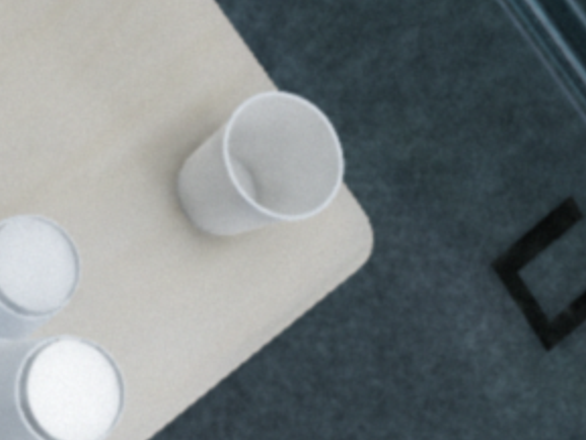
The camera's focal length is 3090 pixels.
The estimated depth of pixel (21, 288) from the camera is 1.8 m.
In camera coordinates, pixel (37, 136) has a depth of 2.1 m.
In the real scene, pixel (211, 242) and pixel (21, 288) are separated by 0.3 m, point to point.
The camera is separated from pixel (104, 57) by 2.1 m.
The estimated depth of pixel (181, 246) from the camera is 2.1 m.
